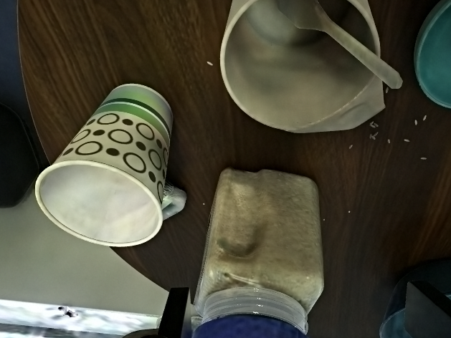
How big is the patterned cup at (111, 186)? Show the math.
Physical size ≈ 12.4 cm
Edges: (71, 234), (172, 117)
Size in pixels = √((172 - 71)² + (234 - 117)²) = 155 px
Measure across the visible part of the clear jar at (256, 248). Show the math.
Physical size ≈ 10.2 cm
Edges: (205, 244), (322, 255)
Size in pixels = √((322 - 205)² + (255 - 244)²) = 118 px
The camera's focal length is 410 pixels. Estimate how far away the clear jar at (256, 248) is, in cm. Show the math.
Distance = focal length × physical size / size in pixels = 410 × 10.2 / 118 = 35.4 cm
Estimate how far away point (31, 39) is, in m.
0.31
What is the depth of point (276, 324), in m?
0.30
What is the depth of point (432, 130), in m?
0.35
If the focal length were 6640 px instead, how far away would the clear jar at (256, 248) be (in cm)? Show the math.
Distance = focal length × physical size / size in pixels = 6640 × 10.2 / 118 = 574.0 cm
